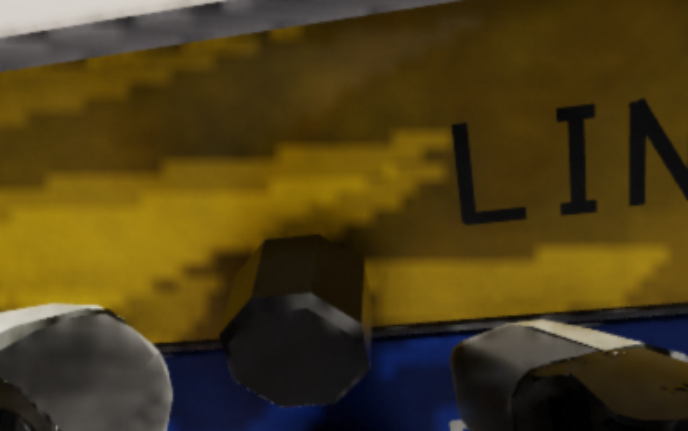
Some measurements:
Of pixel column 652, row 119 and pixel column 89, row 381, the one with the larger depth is pixel column 652, row 119.
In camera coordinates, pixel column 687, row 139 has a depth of 12.4 cm.
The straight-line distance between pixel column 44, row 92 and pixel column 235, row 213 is 3.5 cm.
